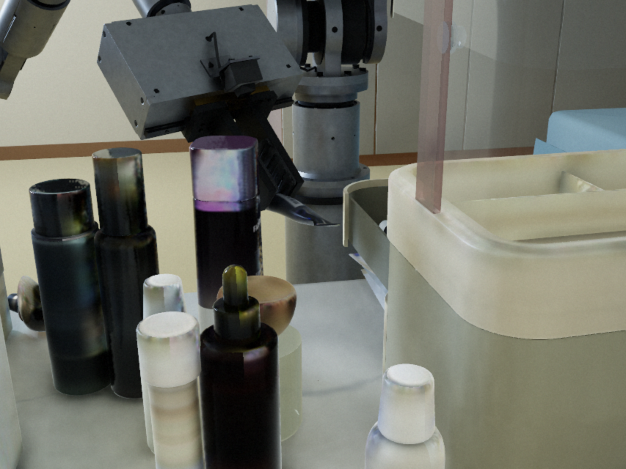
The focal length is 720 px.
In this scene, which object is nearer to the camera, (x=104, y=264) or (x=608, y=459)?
(x=608, y=459)

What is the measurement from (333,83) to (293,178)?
0.486 metres

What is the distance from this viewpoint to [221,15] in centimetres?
60.7

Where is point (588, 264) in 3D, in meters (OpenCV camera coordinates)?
(0.126, 0.014, 0.331)

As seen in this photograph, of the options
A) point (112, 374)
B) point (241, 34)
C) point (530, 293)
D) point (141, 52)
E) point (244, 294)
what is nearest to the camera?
point (530, 293)

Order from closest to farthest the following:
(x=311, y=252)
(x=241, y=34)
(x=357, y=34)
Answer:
1. (x=241, y=34)
2. (x=357, y=34)
3. (x=311, y=252)

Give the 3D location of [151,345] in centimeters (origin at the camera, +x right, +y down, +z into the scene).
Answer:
(-7.8, 5.4, 35.1)

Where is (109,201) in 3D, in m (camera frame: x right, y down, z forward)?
(-0.124, -0.020, 0.439)

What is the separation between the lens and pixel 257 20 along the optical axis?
62.0cm

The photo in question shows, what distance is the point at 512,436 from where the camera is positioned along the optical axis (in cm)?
36.0

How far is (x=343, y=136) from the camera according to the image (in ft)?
3.441

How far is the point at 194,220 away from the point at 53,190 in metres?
0.089

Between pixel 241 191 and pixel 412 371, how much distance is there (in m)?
0.185

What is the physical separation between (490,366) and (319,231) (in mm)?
733

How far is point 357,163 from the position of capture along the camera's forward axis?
1.091 meters

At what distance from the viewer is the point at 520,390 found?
0.351m

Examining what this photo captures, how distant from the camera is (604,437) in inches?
14.53

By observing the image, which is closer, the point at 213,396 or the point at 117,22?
the point at 213,396

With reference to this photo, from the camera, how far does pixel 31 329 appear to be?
22.19 inches

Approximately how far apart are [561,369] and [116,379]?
0.934 ft

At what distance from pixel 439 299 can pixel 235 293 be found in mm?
109

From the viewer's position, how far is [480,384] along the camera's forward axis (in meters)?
0.359

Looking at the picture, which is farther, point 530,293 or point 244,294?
point 244,294
